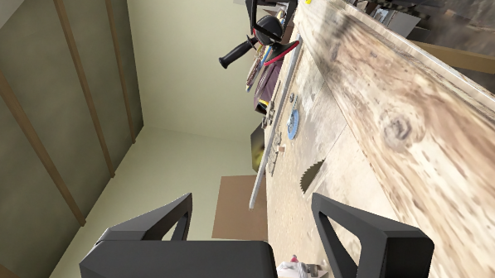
Q: Does pointing the jaws straight at the spot at pixel x=368, y=36 require an upward or a downward shift in the gripper camera image?
A: Up.
Q: In this image, is the saw blade near x=308, y=174 less than 20 inches from the tips of the fingers? True or false?
A: True.
Q: What's the remaining forward stroke to the spot at pixel x=368, y=36, in inches?
A: Approx. 10.3 inches.
Q: To get my fingers lined up with the spot at pixel x=317, y=179, which way and how far do I move sideways, in inches?
A: Right: 7.2 inches.
Q: L/R offset to the spot at pixel x=368, y=36 from the tips, in inches?
A: Right: 8.7 inches.
Q: Camera-to-spot at pixel x=317, y=179 range, in inches?
A: Approx. 20.8 inches.
